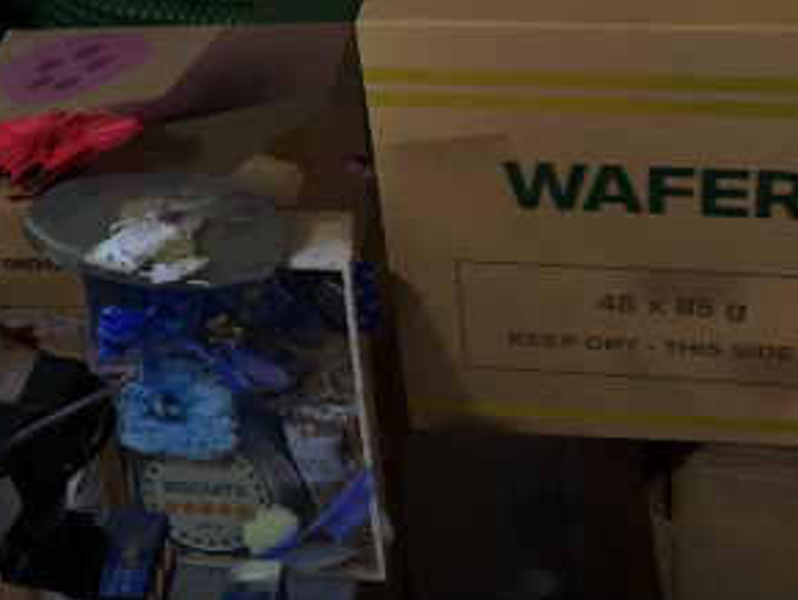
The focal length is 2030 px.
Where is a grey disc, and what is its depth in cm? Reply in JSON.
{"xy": [246, 251], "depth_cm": 181.1}
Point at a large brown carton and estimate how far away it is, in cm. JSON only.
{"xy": [562, 169], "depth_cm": 168.7}
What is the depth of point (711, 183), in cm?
165.9
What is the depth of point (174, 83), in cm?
212.5
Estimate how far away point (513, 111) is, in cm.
165.7
